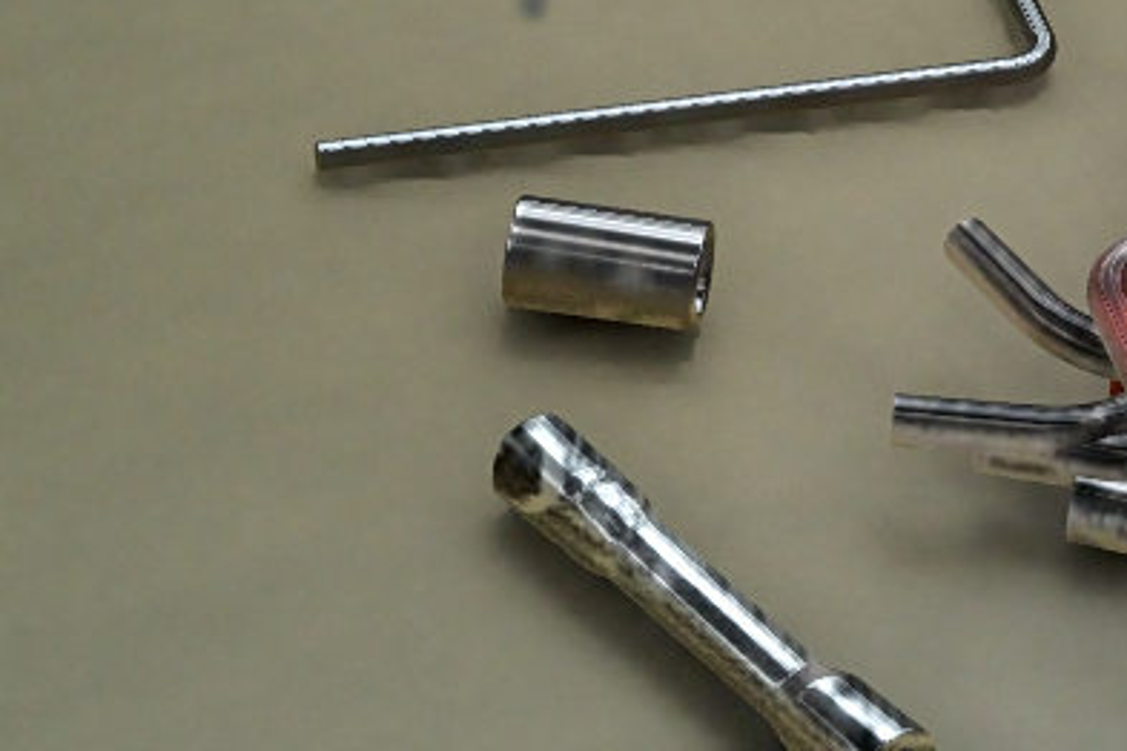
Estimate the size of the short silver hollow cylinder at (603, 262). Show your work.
Physical size ~ 2.7 cm
Edge pixels: (504, 248), (710, 277)
Apparent size = sqrt((710 - 504)**2 + (277 - 248)**2) = 208 px
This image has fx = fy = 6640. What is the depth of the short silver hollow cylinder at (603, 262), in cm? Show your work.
Depth = focal length * physical size / apparent size = 6640 * 2.7 / 208 = 86.2 cm
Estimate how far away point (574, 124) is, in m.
0.836
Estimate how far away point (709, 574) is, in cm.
75.8
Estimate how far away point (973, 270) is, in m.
0.797
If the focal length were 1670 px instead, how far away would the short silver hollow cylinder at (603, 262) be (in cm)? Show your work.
Depth = focal length * physical size / apparent size = 1670 * 2.7 / 208 = 21.7 cm
